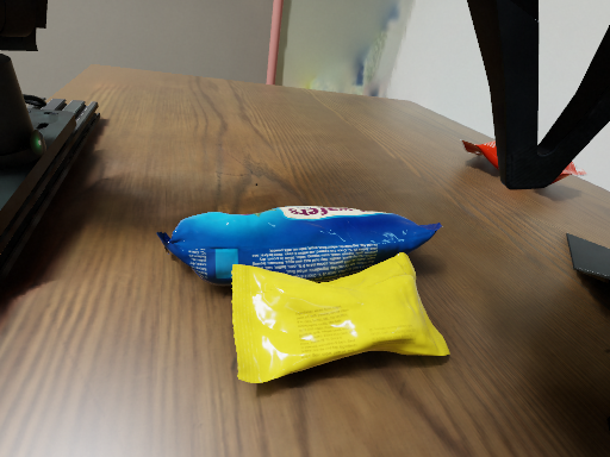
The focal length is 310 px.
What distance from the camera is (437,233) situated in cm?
29.3

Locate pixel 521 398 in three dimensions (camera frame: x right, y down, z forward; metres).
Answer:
(0.115, 0.091, 0.164)

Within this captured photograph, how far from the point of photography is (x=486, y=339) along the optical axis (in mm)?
194

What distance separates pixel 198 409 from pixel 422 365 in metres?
0.117

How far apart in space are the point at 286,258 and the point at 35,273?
14.6 centimetres

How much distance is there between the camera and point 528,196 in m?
0.416

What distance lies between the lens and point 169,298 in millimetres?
180

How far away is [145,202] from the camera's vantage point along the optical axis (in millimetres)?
255

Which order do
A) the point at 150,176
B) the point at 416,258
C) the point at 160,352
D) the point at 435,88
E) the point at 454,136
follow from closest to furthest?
the point at 160,352, the point at 416,258, the point at 150,176, the point at 454,136, the point at 435,88

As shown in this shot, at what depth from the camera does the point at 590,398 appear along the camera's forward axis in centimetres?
17.1

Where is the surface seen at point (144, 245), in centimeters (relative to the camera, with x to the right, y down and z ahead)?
(-11.1, 1.2, 21.3)

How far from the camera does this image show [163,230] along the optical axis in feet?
0.755

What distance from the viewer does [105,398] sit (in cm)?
13.1

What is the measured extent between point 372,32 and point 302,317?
3.603ft

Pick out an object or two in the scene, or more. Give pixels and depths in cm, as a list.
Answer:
- yellow snack wrapper (266, 300): 16.0 cm
- dark box (591, 265): 28.6 cm

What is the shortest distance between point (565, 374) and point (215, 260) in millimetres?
216

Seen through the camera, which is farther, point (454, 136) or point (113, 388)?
point (454, 136)

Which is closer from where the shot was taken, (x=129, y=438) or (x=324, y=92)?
(x=129, y=438)
